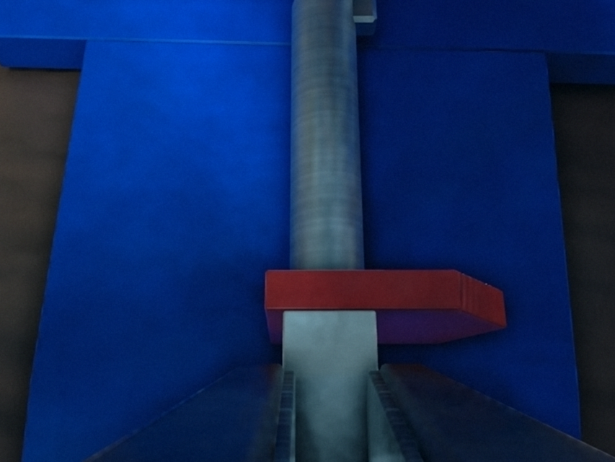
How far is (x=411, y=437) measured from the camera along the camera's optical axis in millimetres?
51

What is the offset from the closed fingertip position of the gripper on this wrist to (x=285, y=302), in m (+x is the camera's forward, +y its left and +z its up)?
(0.004, 0.005, 0.012)

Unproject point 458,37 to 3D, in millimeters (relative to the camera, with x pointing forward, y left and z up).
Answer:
(109, -22, 29)

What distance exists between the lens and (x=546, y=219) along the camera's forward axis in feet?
0.325

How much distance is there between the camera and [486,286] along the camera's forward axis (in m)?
0.085

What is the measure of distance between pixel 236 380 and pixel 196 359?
1.14 inches

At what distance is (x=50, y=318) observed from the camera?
0.094 metres

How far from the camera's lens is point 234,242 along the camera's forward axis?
0.321 feet

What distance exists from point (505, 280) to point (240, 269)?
0.113ft

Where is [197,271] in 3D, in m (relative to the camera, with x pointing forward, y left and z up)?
(0.096, 0.014, -0.005)

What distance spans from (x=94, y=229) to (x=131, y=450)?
0.059 metres

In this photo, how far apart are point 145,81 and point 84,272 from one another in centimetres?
2.9

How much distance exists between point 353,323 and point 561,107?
0.196ft

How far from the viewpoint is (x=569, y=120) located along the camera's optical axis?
4.58 inches

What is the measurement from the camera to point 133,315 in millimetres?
94

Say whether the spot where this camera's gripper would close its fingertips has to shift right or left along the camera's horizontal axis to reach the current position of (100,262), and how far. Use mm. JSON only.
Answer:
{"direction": "left", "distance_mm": 30}

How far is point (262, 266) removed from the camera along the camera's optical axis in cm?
9.7

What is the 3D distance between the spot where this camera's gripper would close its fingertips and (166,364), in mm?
26

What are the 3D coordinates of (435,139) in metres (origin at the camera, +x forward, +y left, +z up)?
(0.103, -0.018, 0.013)

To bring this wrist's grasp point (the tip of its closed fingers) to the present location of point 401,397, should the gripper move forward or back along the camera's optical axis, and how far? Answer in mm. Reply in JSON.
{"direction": "back", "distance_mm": 17}

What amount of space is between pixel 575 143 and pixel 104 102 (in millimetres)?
71

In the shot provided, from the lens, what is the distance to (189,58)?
108 mm
